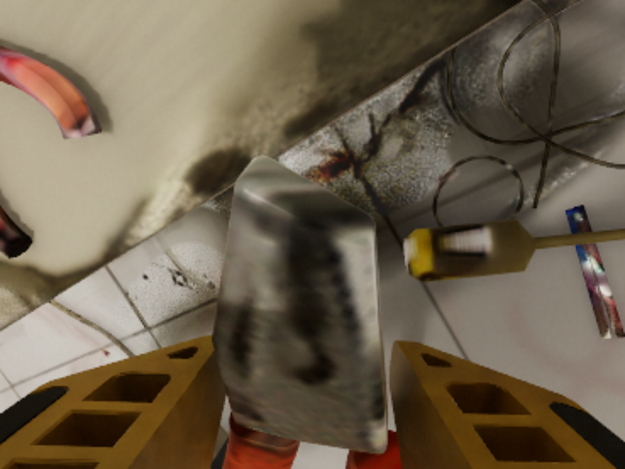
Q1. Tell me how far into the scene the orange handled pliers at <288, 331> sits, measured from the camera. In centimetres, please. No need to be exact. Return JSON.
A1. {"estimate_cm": 7}

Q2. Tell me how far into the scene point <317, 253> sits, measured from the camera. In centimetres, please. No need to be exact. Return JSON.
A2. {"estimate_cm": 6}

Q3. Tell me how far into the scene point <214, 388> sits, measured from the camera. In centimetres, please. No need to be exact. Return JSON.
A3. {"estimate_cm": 9}

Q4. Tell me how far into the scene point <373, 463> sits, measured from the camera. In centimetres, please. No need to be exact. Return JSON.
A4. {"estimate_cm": 10}

